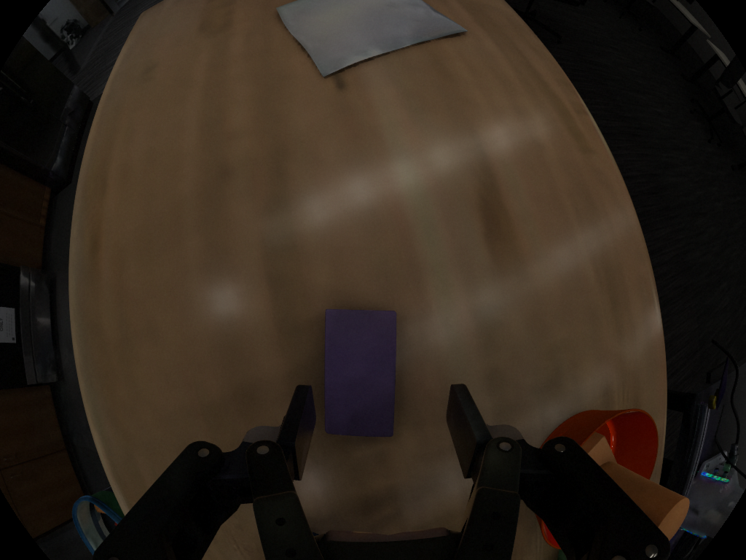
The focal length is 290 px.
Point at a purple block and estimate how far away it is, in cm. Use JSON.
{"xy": [361, 343], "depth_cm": 15.4}
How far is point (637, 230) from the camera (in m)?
0.202
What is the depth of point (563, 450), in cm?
6.8
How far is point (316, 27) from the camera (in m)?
0.232
